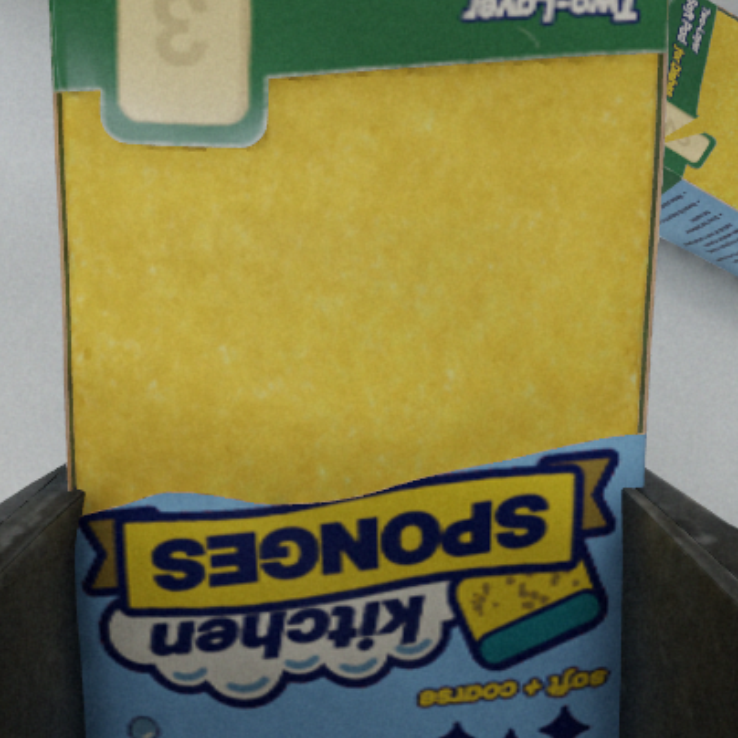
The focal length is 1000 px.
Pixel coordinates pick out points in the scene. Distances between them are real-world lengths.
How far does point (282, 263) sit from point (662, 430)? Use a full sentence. The 3D distance between point (662, 430) and point (282, 263) comes to 28.3 centimetres.
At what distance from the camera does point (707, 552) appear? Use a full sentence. In this image, the depth of point (707, 552) is roughly 9.9 centimetres.
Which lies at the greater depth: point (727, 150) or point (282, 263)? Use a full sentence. Given point (727, 150) and point (282, 263), the farther one from the lens is point (727, 150).
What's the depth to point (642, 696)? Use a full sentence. The distance between the lens and point (642, 696) is 11.6 centimetres.
